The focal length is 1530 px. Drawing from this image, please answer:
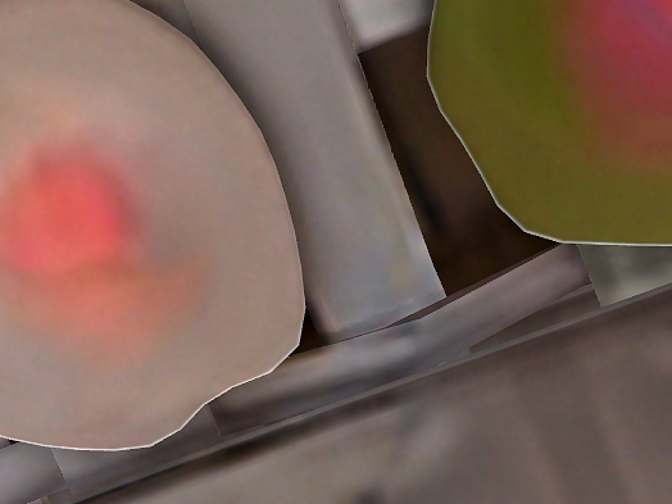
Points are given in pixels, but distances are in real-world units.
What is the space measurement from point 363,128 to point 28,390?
59 millimetres

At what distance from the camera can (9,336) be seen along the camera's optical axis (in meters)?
0.210

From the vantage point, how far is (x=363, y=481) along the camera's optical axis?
21.2 centimetres

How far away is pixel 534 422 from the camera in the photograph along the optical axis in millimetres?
209

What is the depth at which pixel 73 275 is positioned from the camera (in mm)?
208

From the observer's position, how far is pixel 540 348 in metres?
0.206

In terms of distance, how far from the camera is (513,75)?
19.7 centimetres

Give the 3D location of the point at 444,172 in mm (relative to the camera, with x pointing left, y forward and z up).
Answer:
(-15, 218, 11)

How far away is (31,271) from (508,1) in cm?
7.3

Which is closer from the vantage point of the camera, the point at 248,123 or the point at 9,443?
the point at 248,123

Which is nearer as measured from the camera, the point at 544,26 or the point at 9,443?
the point at 544,26

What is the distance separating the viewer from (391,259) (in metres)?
0.211

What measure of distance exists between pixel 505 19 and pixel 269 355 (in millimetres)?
55

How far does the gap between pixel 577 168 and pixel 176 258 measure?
54 millimetres

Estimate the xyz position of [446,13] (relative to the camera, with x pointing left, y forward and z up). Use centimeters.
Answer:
(-1.4, 19.6, 3.0)

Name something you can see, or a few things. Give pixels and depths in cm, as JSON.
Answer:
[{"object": "pale disc", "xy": [73, 204], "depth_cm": 20.5}, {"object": "green cracker", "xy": [573, 99], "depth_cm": 19.8}]

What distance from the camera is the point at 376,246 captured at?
21.0 cm
